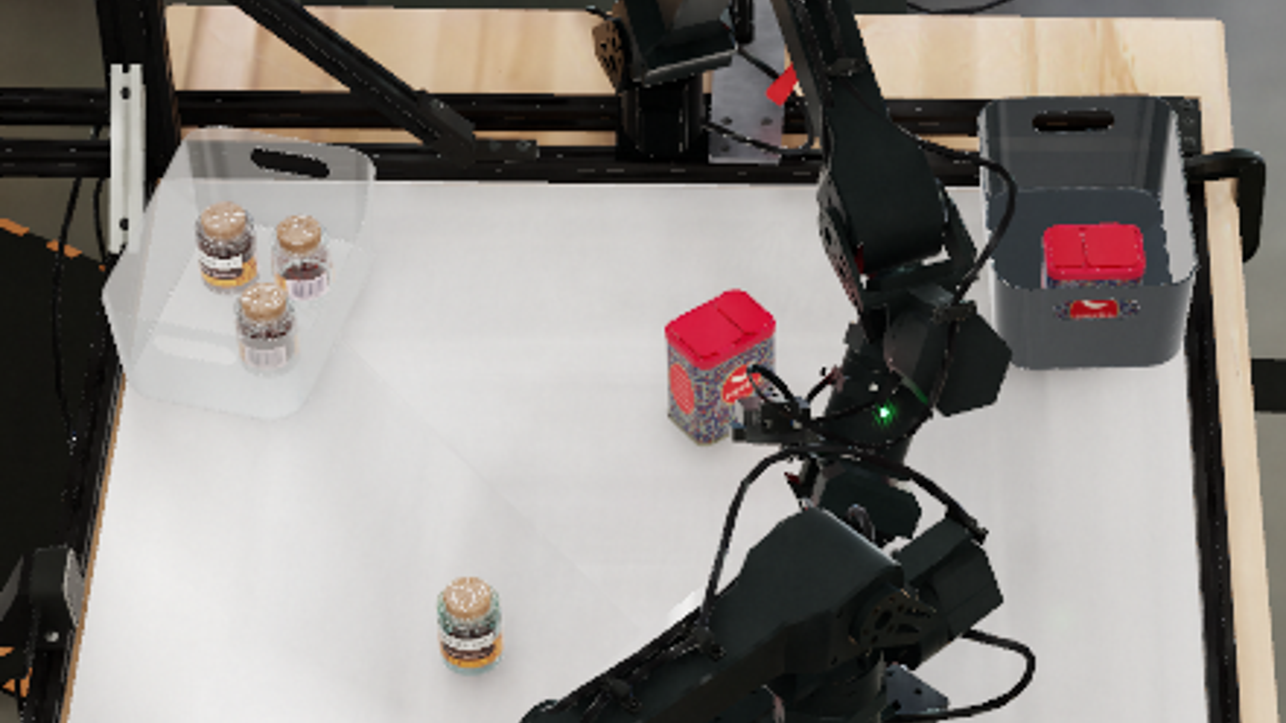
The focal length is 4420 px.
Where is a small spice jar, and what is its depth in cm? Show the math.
Location: (240, 266)
Edges: (227, 201), (227, 294)
Span in the image = 294 - 201 = 93 px
Physical span ≈ 6.4 cm
Distance from the camera = focal length * physical span / span in the image = 4420 * 6.4 / 93 = 304.2 cm
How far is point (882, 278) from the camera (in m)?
2.655
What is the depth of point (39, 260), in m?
4.245
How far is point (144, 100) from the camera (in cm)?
304.9
